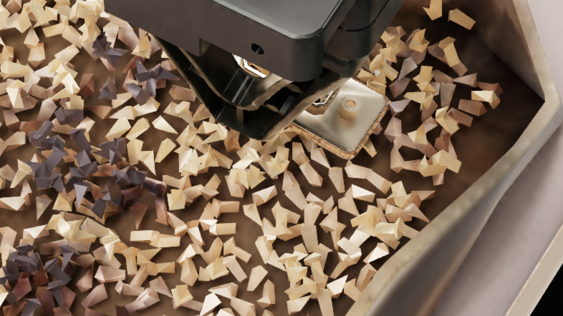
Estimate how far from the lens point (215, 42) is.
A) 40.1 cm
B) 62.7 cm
A
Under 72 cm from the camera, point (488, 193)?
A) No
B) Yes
B
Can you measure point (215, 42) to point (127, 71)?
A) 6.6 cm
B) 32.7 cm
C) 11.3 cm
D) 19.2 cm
C
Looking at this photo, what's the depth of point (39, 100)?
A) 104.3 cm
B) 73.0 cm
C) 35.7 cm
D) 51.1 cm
D
